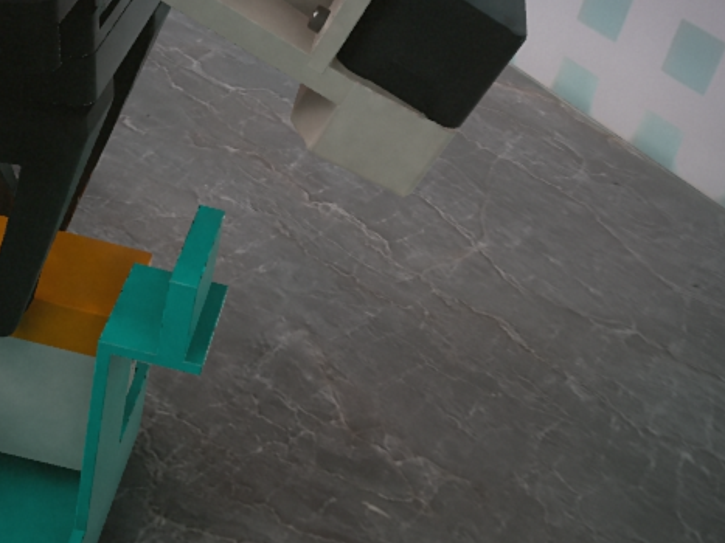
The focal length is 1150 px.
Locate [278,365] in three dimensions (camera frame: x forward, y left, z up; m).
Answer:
(0.381, 0.028, -0.031)

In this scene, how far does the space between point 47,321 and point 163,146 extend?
20.4 cm

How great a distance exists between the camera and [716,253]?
0.509 metres

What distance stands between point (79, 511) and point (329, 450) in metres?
0.101

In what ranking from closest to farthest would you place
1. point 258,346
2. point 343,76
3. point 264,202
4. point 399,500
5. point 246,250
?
1. point 343,76
2. point 399,500
3. point 258,346
4. point 246,250
5. point 264,202

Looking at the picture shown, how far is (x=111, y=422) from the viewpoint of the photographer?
0.272 metres

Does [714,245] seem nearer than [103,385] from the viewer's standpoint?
No

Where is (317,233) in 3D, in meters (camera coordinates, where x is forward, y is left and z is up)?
(0.449, 0.018, 0.015)

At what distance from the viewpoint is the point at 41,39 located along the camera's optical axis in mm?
199

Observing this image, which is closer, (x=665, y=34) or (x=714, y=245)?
(x=714, y=245)

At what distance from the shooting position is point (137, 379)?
1.056ft

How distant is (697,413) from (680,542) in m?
0.067

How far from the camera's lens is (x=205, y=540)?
0.316 m

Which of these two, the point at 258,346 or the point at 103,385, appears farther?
the point at 258,346

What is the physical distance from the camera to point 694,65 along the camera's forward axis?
23.24 inches

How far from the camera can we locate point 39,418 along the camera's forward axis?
299 mm

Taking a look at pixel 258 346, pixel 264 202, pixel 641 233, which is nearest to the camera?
pixel 258 346

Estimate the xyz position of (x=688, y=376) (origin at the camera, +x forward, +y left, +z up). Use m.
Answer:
(0.430, -0.122, -0.039)

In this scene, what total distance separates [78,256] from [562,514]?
16.9 centimetres

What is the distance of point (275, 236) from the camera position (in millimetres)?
440

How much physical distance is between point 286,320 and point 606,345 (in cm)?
12.4

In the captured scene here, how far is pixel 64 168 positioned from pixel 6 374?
82 millimetres

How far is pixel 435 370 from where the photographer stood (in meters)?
0.398
